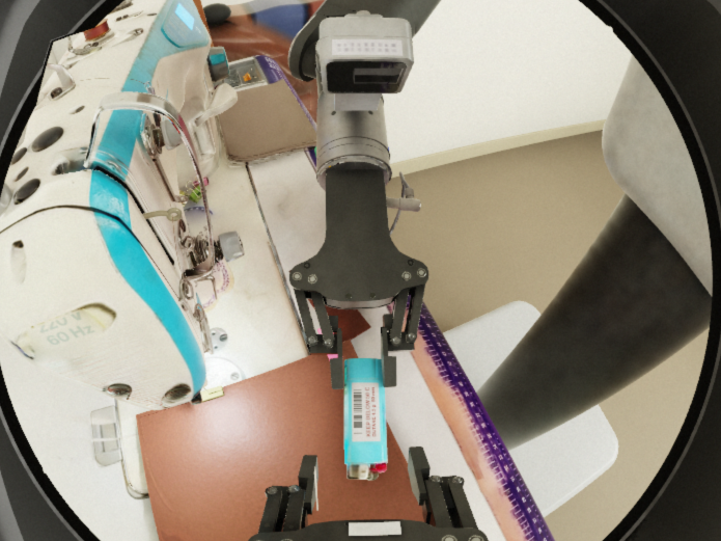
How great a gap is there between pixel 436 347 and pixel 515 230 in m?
1.206

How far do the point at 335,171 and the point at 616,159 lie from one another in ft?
0.627

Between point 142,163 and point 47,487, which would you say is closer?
point 47,487

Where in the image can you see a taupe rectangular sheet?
(262, 107)

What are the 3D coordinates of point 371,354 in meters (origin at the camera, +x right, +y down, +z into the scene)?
(0.009, 0.068, 0.304)

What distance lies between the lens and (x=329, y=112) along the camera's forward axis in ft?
0.914

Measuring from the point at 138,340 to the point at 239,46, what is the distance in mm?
734

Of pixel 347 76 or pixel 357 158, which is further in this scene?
pixel 357 158

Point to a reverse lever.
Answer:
(227, 95)

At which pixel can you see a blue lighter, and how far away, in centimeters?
(367, 432), 21.8 centimeters

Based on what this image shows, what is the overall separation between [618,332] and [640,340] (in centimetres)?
2.0

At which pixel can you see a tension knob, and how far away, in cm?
(226, 246), 20.4 cm

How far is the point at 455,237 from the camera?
4.444 ft

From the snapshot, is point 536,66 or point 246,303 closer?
point 246,303

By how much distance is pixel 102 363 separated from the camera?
0.455 feet

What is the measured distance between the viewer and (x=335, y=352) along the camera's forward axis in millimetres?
236

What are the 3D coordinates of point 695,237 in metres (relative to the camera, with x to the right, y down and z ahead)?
(0.185, -0.017, 0.154)

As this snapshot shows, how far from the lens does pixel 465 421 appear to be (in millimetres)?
273

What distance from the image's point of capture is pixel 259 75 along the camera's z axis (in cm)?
59.9

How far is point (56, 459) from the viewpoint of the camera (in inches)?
9.19

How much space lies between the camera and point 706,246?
14.8 centimetres
